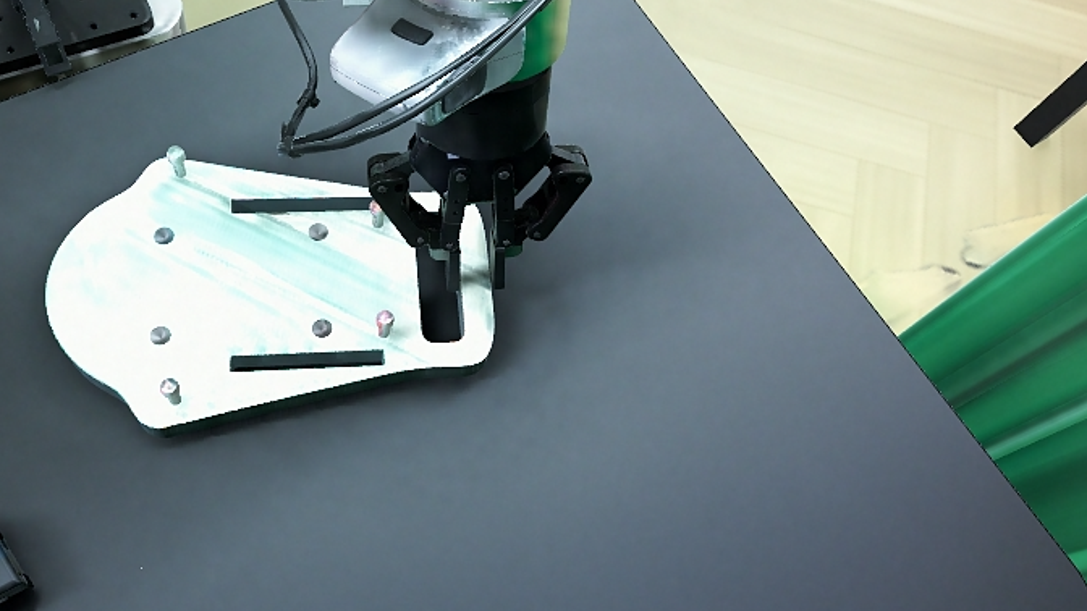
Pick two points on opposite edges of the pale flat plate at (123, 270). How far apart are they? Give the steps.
True span ≈ 28.2 cm
Edges: (48, 317), (483, 227)
Span in the image = √((483 - 48)² + (317 - 227)²) = 444 px
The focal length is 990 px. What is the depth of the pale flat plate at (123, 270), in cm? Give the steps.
Depth = focal length · true span / span in the image = 990 · 28.2 / 444 = 62.9 cm
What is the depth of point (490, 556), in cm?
60.4
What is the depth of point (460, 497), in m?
0.617
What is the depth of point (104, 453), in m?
0.602
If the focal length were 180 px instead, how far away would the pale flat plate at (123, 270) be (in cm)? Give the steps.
Depth = focal length · true span / span in the image = 180 · 28.2 / 444 = 11.4 cm
